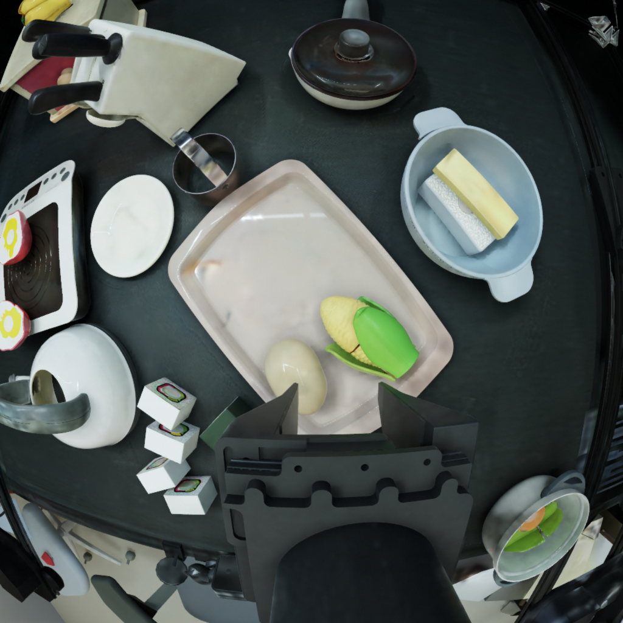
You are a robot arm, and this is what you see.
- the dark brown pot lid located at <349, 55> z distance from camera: 199 millimetres
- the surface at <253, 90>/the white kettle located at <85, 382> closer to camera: The white kettle located at <85, 382>
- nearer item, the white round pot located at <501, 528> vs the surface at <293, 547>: The surface at <293, 547>
